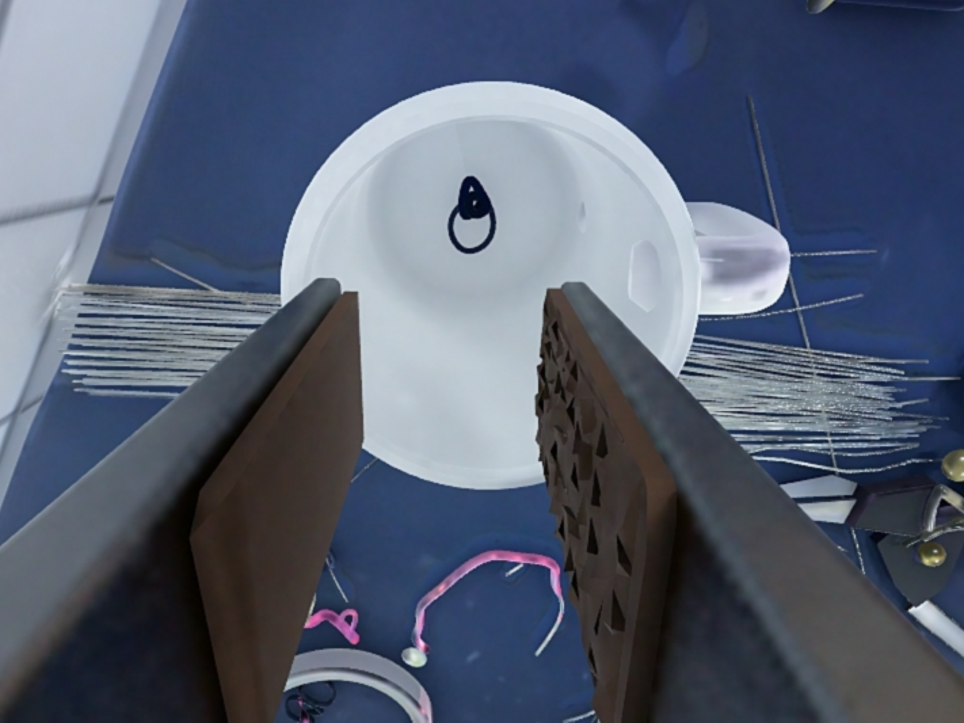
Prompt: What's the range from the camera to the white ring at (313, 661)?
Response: Roughly 259 mm.

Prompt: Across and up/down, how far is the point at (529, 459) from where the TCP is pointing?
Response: Right by 15 mm; down by 29 mm.

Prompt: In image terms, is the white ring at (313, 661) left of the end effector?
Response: Yes.

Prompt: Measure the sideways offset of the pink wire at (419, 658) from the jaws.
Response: Left by 19 mm.

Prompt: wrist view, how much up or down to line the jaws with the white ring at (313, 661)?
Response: Down by 201 mm.

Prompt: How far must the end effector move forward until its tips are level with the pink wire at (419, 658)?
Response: Roughly 125 mm.

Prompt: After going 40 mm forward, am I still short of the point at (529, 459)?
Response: No.

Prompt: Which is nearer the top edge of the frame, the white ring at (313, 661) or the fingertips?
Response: The fingertips.

